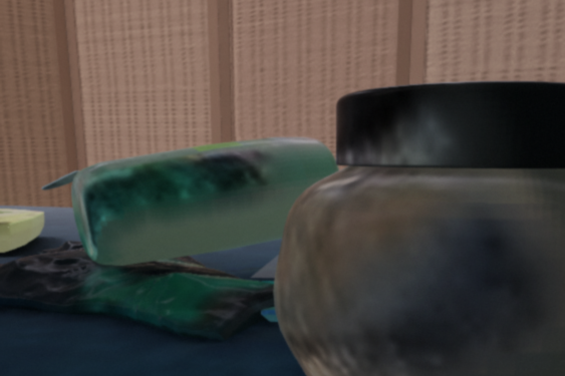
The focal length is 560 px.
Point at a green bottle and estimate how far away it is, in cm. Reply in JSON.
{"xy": [121, 216], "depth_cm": 24.8}
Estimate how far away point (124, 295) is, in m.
0.248
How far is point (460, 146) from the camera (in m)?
0.113
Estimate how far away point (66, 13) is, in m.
1.609
